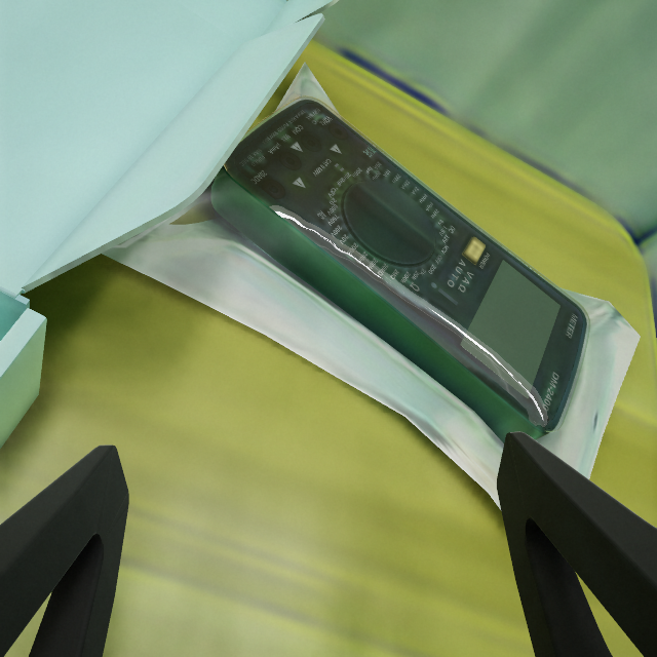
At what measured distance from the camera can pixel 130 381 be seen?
7.80 inches

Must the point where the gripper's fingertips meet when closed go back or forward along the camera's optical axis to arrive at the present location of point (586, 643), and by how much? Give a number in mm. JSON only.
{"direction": "back", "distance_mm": 20}

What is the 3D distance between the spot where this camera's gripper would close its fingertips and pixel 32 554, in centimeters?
4.9

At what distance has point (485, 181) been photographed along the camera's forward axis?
0.339 meters

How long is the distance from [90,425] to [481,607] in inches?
5.82

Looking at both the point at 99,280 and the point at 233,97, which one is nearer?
the point at 233,97

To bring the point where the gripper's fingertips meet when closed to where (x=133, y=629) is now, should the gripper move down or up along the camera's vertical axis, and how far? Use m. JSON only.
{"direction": "down", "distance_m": 0.058}

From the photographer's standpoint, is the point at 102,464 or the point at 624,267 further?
the point at 624,267

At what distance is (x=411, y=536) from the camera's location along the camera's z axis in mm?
216

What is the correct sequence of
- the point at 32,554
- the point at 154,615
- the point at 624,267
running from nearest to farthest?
the point at 32,554
the point at 154,615
the point at 624,267

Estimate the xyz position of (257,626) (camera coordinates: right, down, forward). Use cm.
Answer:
(-2.1, 8.9, 18.0)

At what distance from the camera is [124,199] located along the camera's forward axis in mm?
158

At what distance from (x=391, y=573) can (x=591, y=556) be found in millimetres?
140

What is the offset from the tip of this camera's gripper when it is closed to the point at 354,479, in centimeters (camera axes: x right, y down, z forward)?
(1.2, 3.0, 10.6)

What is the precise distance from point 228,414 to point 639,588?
0.156 meters

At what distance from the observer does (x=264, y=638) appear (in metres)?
0.179

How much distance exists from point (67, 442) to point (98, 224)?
0.228ft

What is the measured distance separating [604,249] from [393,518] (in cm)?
23.0

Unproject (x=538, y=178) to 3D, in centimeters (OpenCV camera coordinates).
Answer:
(12.6, -9.0, 36.4)

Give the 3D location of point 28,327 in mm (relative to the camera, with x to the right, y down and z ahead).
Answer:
(-70, 0, 142)

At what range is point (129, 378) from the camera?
0.199m

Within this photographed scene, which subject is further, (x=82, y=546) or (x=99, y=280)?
(x=99, y=280)

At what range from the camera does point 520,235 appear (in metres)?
0.329

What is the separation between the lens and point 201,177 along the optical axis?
0.141m

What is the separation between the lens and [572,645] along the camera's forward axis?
3.57 inches

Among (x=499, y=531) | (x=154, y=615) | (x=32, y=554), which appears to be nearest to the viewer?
(x=32, y=554)
